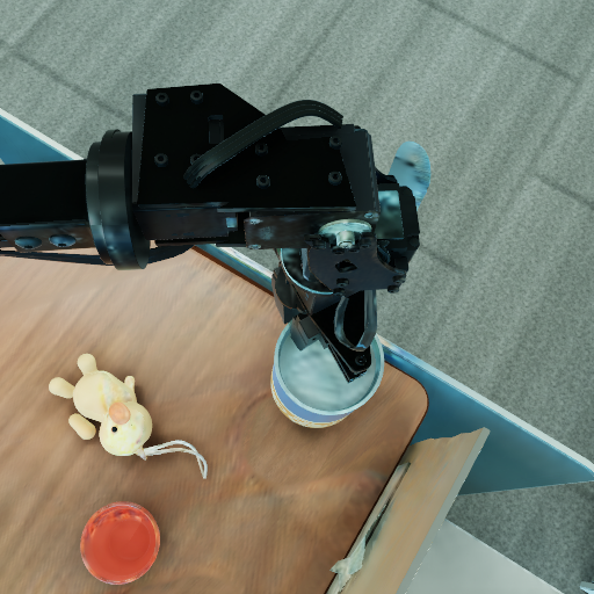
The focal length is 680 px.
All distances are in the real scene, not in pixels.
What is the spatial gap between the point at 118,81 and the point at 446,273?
74.4 centimetres

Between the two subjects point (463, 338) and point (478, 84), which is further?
point (478, 84)

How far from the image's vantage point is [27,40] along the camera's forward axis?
1375 millimetres

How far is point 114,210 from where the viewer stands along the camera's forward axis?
0.716 feet

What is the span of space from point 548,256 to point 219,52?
765 millimetres

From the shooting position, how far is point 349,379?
1.153 ft

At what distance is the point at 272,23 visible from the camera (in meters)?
1.41

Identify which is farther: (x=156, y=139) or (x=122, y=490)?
(x=122, y=490)

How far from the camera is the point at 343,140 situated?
0.775ft

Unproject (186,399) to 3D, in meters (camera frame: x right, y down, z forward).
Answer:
(-0.076, 0.071, 0.469)

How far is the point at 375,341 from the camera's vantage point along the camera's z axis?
40.0 cm

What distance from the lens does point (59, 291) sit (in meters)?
0.49

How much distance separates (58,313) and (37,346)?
2.7cm

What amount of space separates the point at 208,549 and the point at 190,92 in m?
0.31

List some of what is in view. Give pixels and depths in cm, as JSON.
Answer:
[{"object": "flattened carton", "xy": [404, 547], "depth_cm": 31.1}, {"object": "red bowl", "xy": [121, 560], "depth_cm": 43.3}, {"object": "yellow toy animal", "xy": [133, 432], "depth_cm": 43.2}]

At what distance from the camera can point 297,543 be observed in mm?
443

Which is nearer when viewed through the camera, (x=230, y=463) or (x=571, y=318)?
(x=230, y=463)

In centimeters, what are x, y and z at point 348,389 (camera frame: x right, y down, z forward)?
(3.0, 5.4, 39.8)
